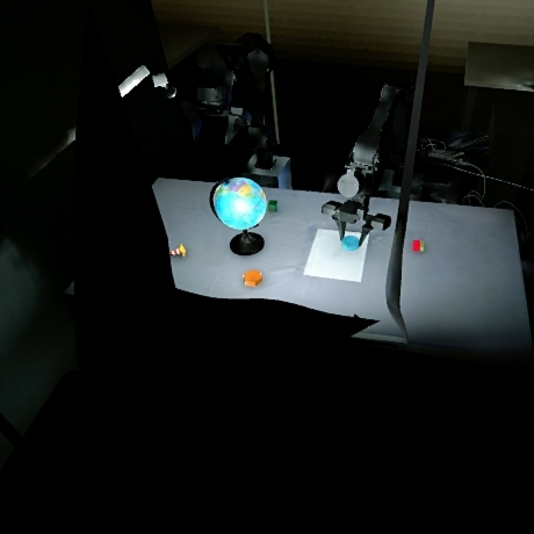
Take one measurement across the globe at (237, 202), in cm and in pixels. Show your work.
True span: about 23.4 cm
Edges: (226, 177), (260, 250)
Apparent span = sqrt((260 - 226)^2 + (250 - 177)^2) = 81 px
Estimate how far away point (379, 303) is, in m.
1.216
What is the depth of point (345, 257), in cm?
134.9
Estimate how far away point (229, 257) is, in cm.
135.0
